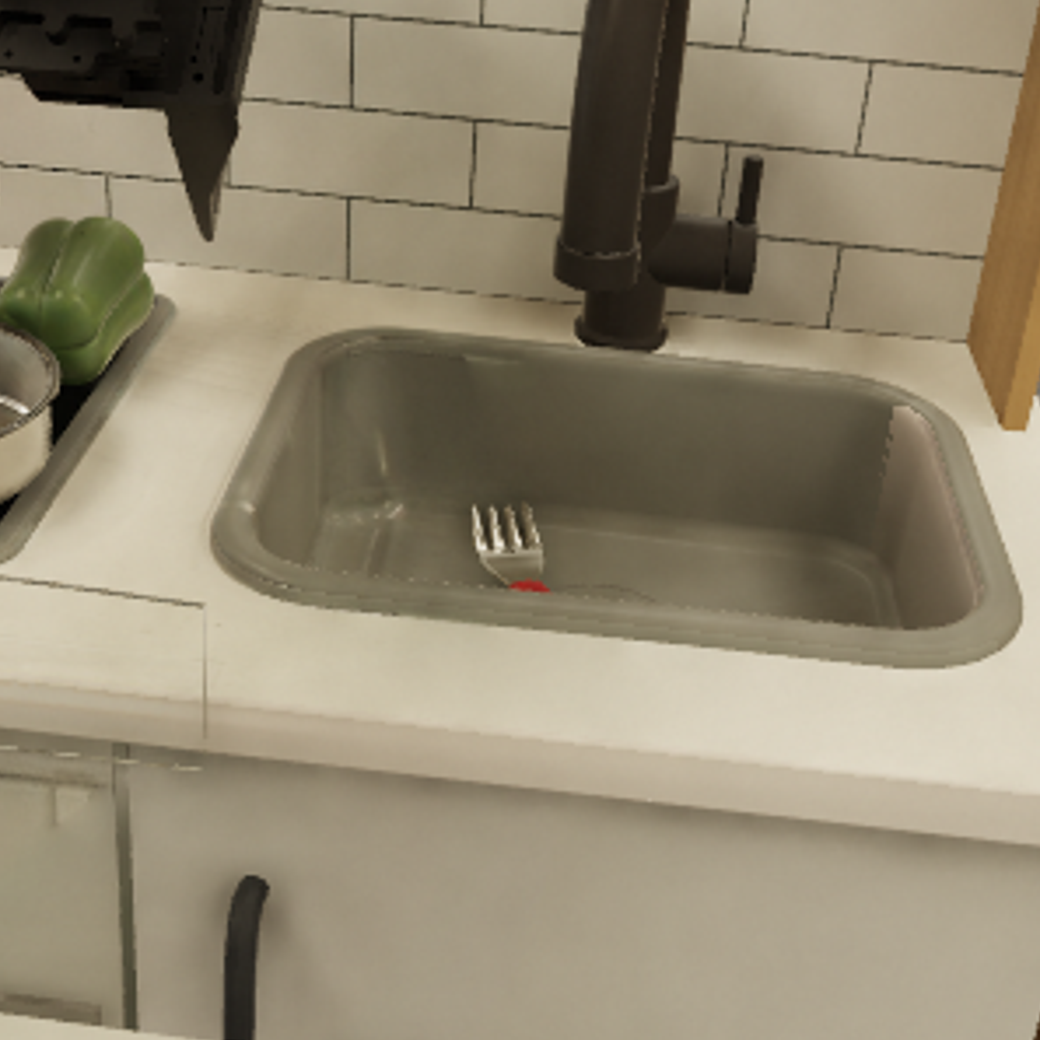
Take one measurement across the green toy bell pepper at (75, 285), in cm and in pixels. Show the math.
Physical size ≈ 5.0 cm
Opposite edges: (25, 235), (125, 336)
Apparent size = √((125 − 25)² + (336 − 235)²) = 142 px
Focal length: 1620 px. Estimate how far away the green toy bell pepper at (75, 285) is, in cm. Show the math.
Distance = focal length × physical size ÷ apparent size = 1620 × 5.0 ÷ 142 = 57.0 cm
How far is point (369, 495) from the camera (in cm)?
63.2
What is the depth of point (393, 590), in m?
0.459
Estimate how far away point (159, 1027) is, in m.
0.483
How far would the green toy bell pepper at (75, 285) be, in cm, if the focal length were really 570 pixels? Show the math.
Distance = focal length × physical size ÷ apparent size = 570 × 5.0 ÷ 142 = 20.1 cm
